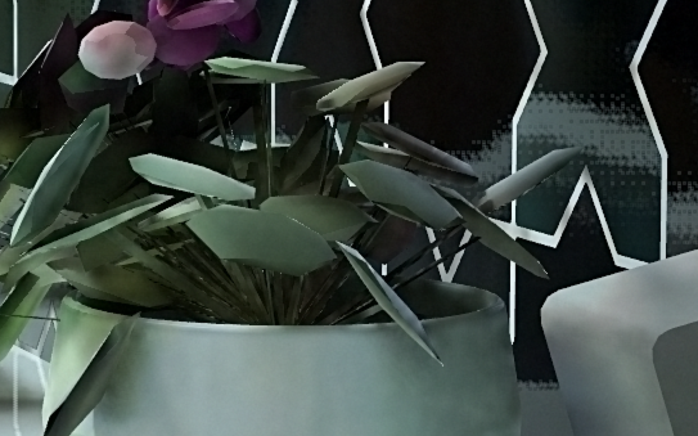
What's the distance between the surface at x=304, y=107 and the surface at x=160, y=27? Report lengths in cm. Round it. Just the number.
4

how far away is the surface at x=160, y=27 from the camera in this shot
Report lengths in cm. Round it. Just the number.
115

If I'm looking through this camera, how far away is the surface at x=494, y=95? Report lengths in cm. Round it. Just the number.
132

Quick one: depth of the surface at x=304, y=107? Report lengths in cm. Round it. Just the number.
116

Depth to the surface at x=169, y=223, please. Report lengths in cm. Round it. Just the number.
114

